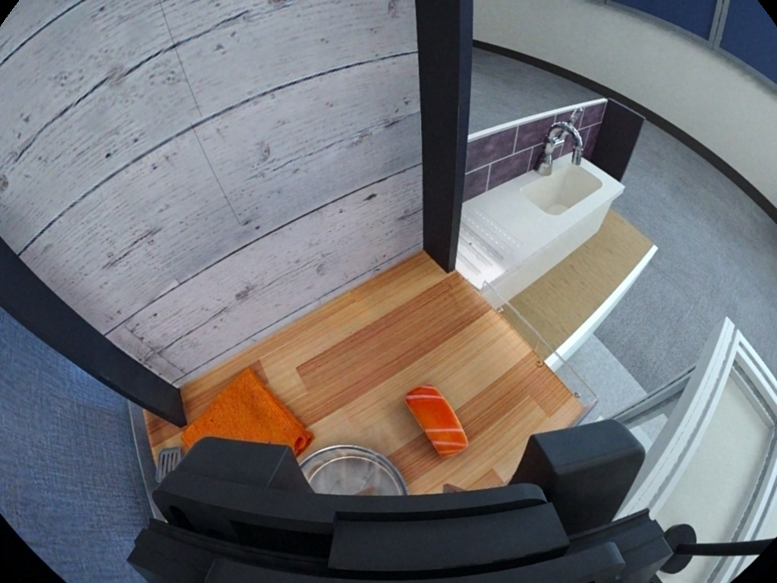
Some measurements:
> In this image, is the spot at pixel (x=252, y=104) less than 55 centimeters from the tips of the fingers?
Yes.
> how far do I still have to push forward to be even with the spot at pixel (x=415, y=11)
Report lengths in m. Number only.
0.10
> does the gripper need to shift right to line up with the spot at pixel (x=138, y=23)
No.
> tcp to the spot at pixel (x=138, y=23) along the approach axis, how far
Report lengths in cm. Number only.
1
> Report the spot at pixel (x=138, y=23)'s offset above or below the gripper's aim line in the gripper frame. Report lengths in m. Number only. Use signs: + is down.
-0.24
